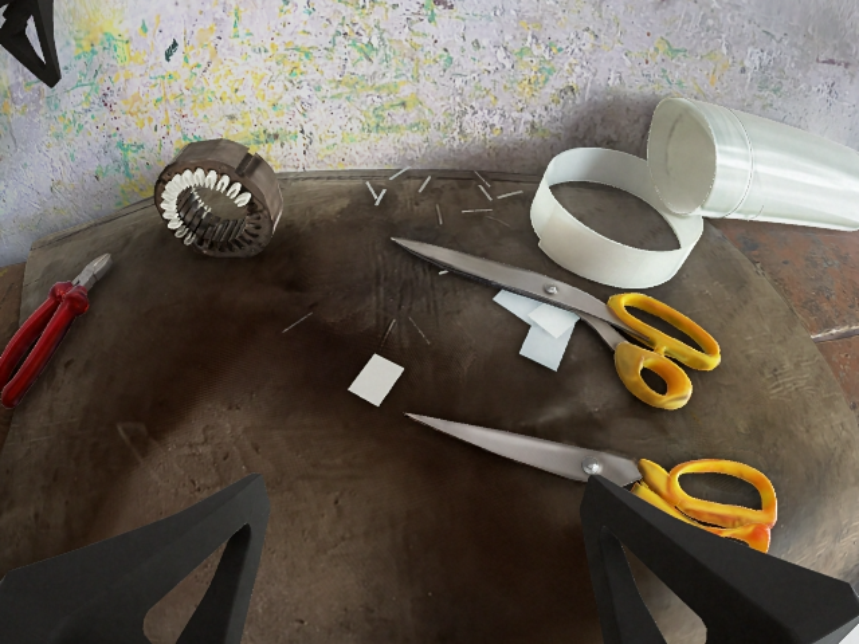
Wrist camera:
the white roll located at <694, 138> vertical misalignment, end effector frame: 0.137 metres up
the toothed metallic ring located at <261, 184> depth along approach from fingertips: 0.201 metres
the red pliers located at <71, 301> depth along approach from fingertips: 0.177 metres
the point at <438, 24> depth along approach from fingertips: 0.276 metres
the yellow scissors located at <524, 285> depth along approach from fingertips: 0.204 metres
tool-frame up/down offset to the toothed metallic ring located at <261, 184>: 0.077 metres up
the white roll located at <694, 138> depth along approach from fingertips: 0.322 metres
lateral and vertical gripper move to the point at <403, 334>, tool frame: 0.017 metres left / 0.024 metres down
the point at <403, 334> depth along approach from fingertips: 0.176 metres
